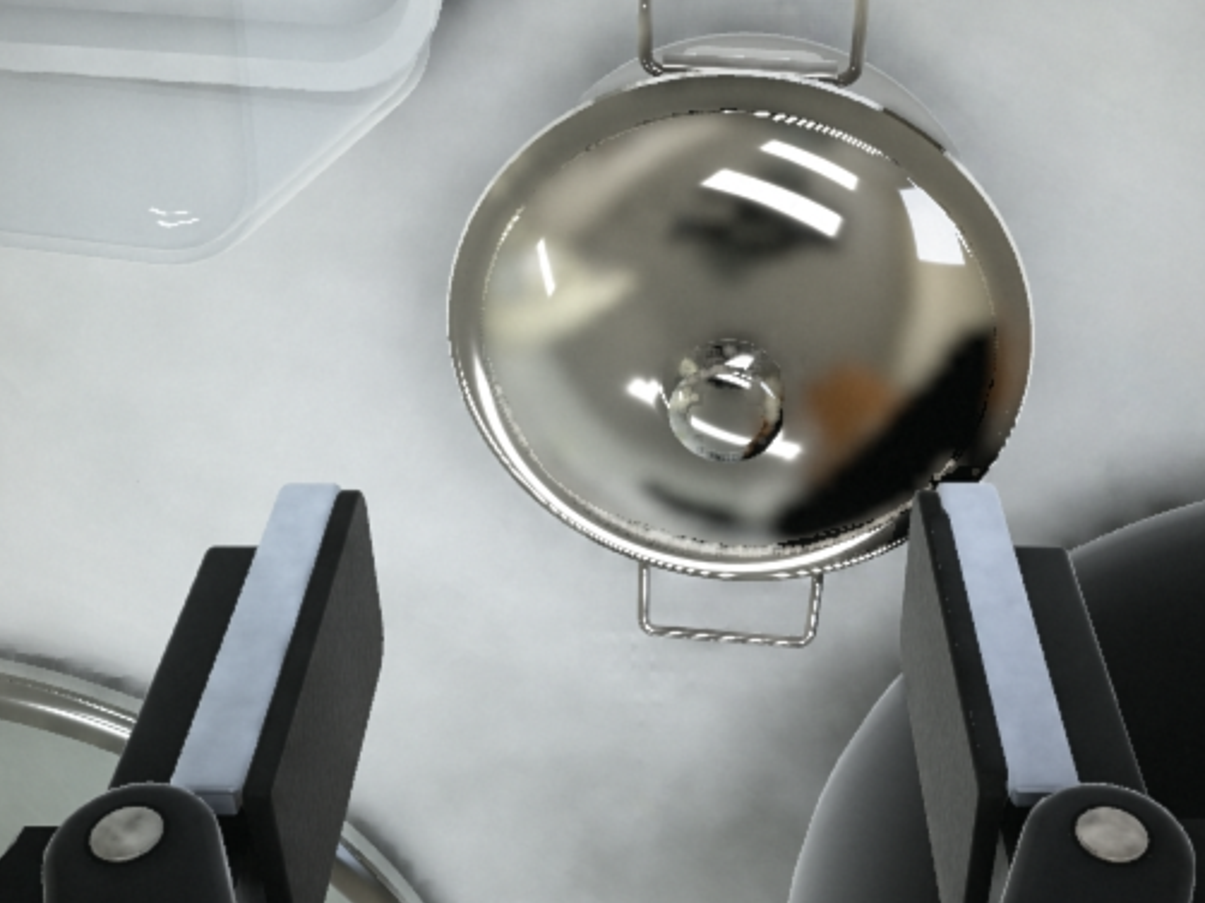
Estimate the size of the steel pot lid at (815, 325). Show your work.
Real size ≈ 9.6 cm
Opposite edges: (447, 325), (1033, 325)
Size in the image = 1033 - 447 = 586 px
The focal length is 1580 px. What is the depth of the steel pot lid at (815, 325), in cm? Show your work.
Distance from the camera = focal length · real size / size in the image = 1580 · 9.6 / 586 = 25.9 cm
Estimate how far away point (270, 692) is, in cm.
12.6
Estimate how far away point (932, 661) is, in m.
0.14
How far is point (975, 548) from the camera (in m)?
0.14
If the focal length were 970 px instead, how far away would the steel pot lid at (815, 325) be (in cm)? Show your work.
Distance from the camera = focal length · real size / size in the image = 970 · 9.6 / 586 = 15.9 cm
